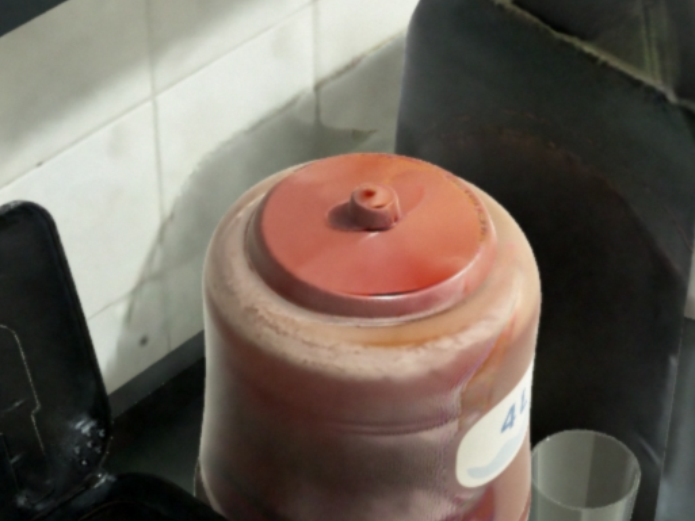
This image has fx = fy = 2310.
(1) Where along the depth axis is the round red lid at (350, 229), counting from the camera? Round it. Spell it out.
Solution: Four feet.
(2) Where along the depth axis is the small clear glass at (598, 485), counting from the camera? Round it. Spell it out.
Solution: Five feet.
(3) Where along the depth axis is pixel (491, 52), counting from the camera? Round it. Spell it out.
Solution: Five feet.
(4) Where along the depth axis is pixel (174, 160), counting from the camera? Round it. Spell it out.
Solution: Five feet.
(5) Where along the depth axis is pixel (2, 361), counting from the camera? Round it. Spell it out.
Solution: Four feet.
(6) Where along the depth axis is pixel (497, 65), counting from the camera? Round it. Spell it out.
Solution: Five feet.
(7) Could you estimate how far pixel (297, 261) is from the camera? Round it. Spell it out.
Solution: Four feet.
